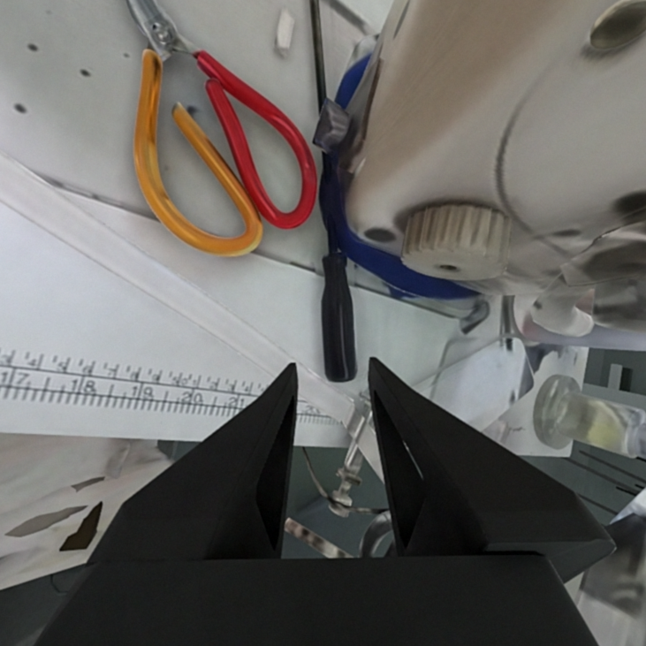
Prompt: Please tell me the depth of the sewing machine dial located at column 439, row 239 as seen from the camera. Answer in centimeters.
Response: 9.3

Prompt: Please tell me the depth of the small white block located at column 288, row 21 as seen from the camera. Answer in centimeters.
Response: 15.0

Prompt: Please tell me the depth of the spot at column 489, row 550 as seen from the camera. Answer in centimeters.
Response: 3.6

